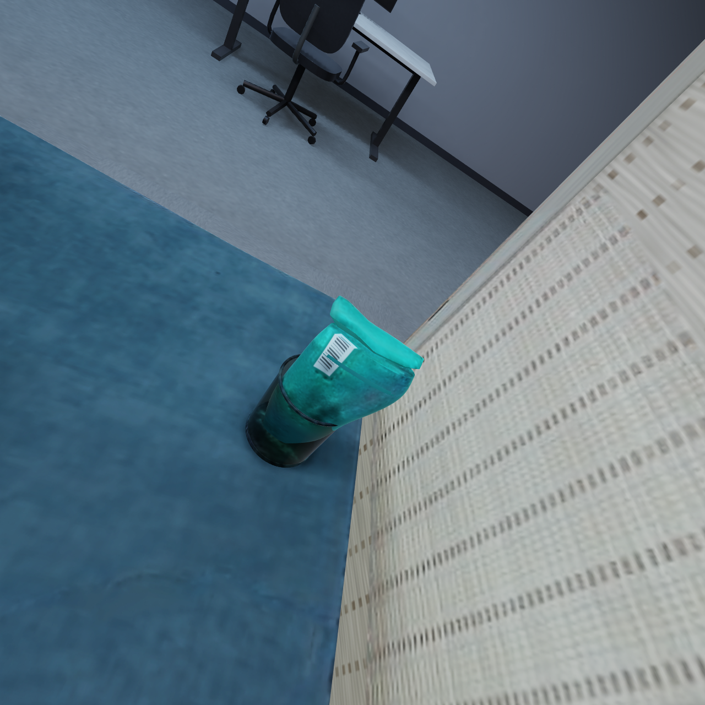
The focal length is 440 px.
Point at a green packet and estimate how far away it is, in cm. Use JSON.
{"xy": [339, 394], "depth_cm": 40.5}
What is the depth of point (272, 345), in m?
0.589
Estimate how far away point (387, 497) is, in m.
0.620
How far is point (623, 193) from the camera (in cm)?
44.1
